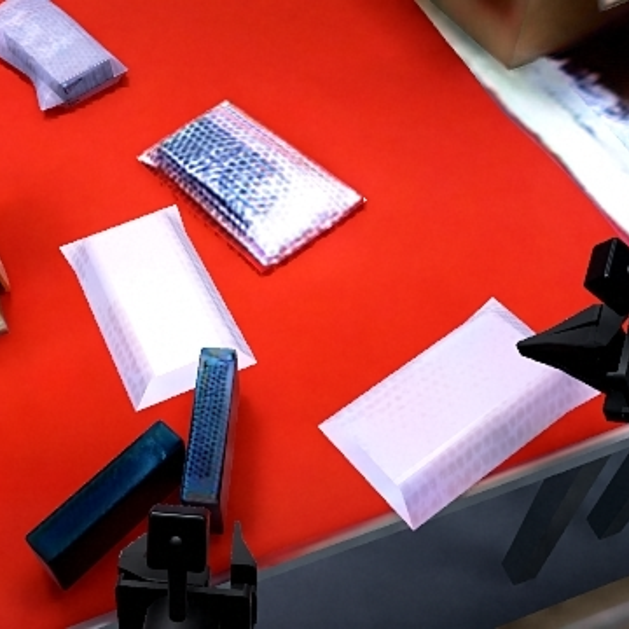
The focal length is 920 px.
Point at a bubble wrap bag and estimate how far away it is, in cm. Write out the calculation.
Location: (161, 318)
Opposite edges: (101, 331), (211, 280)
Size in the image = √((211 − 101)² + (331 − 280)²) = 121 px
Physical size ≈ 12.7 cm
Distance from the camera = focal length × physical size ÷ size in the image = 920 × 12.7 ÷ 121 = 96.6 cm
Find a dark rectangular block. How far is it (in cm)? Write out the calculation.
Location: (81, 542)
Opposite edges: (42, 566), (183, 441)
Size in the image = √((183 − 42)² + (566 − 441)²) = 188 px
Physical size ≈ 15.7 cm
Distance from the camera = focal length × physical size ÷ size in the image = 920 × 15.7 ÷ 188 = 76.8 cm
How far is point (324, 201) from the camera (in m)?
1.01
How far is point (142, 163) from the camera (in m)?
1.09
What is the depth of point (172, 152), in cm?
106.6
